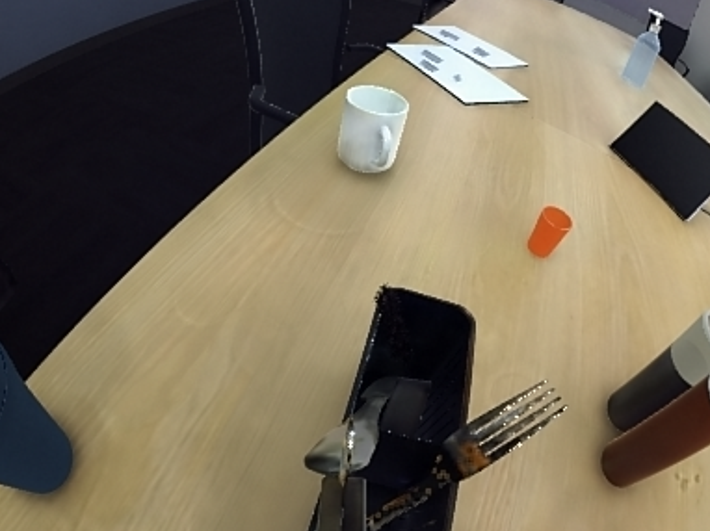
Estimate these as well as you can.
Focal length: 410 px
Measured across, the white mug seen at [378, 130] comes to 2.9 in.
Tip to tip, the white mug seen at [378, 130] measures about 4.5 in.
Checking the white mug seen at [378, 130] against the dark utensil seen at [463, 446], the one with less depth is the dark utensil.
